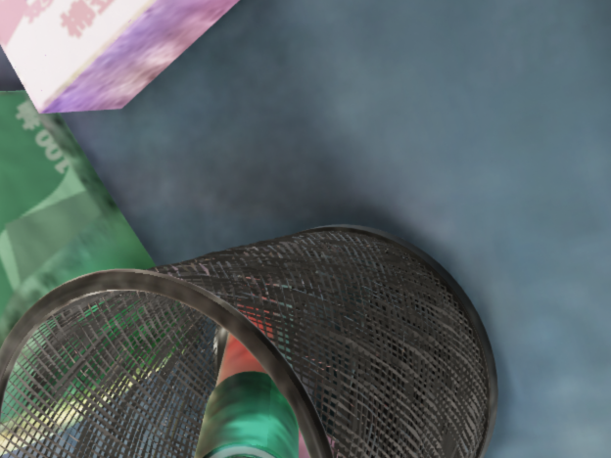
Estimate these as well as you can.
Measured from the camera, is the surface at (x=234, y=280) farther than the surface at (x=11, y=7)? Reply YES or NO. NO
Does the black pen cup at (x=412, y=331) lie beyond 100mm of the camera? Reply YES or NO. YES
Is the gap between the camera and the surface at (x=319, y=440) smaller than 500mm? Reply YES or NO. YES
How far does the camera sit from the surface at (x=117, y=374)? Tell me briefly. Estimated at 281mm.
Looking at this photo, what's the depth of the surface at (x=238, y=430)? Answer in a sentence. I'd estimate 182mm.
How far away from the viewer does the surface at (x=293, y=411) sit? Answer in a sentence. It's about 205mm away.
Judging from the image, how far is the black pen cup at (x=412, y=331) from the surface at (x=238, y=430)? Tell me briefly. Best guess: 83mm.
